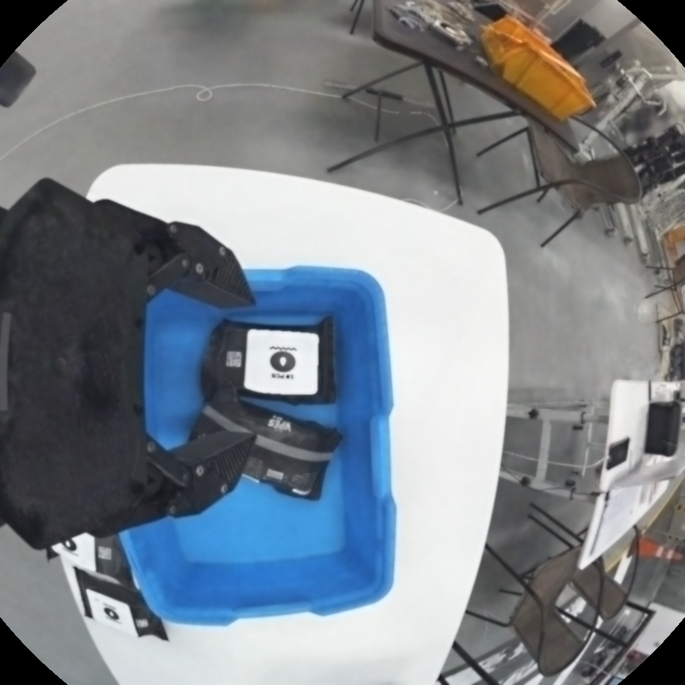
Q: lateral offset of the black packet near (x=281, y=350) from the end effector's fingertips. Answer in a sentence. It's 0.1 in right.
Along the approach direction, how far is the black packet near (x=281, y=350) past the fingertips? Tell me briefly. Around 2.5 in forward.
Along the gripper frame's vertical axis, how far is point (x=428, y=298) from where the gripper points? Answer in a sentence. Go 3.4 in up.
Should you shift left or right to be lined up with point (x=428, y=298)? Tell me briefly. Easy: right.
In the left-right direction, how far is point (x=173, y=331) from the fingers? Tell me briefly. About 4.3 in left.
